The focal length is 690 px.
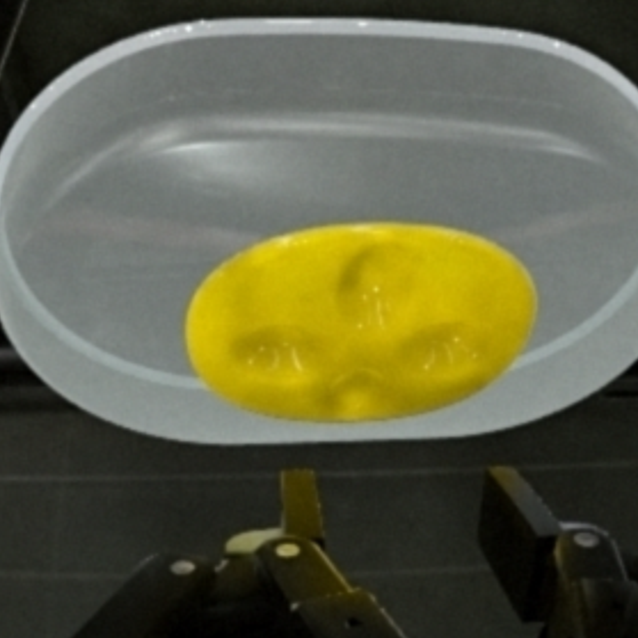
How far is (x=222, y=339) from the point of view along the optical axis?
0.199 metres

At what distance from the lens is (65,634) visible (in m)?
0.264

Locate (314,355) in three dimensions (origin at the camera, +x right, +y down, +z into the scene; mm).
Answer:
(-1, 11, 210)

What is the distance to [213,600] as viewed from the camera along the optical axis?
0.108 metres

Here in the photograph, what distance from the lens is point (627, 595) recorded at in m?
0.093

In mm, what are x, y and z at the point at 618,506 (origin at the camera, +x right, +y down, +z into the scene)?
(150, 88, 310)

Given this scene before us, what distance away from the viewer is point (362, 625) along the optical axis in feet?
0.287

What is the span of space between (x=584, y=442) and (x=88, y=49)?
0.285 m

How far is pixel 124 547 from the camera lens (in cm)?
28.9

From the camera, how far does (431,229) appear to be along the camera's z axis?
0.580ft

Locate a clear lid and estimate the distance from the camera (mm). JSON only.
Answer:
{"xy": [488, 206], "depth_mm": 175}

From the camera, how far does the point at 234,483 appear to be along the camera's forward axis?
31.0 centimetres
